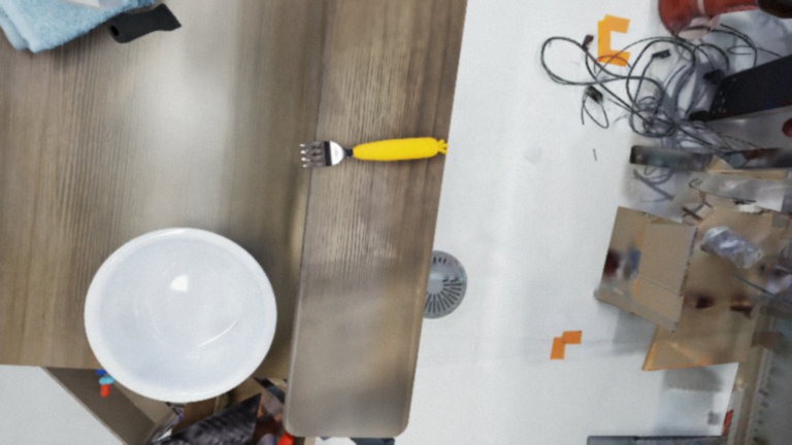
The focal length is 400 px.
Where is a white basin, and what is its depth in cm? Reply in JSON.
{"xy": [175, 280], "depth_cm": 52.6}
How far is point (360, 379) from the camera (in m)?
0.450
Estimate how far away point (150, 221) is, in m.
0.519
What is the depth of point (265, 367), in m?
0.560
